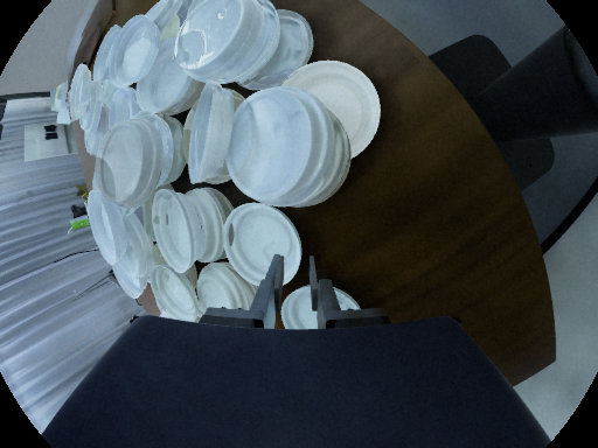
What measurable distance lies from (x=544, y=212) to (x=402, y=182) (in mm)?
1449

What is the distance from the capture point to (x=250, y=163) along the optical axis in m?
0.155

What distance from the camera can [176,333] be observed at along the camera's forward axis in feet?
0.232

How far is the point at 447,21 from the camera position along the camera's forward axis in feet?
2.336

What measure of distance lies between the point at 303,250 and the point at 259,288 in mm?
90

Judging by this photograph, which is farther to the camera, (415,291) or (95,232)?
(95,232)

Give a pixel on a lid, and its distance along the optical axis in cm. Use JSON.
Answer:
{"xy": [286, 165], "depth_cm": 13.9}

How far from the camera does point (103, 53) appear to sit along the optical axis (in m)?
0.187

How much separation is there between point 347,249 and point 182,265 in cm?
17.4

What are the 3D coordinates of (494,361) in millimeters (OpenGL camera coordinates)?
(211, -148, -151)

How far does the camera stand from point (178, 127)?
0.204m

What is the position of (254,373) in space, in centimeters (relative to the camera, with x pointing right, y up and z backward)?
(-1.3, -4.4, -5.7)

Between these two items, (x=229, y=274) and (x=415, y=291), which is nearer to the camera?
(x=415, y=291)

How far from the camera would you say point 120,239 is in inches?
7.59

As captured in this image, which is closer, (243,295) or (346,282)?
(346,282)

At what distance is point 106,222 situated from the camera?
213 mm

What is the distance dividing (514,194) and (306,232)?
0.181 meters

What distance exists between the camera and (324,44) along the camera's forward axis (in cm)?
14.9
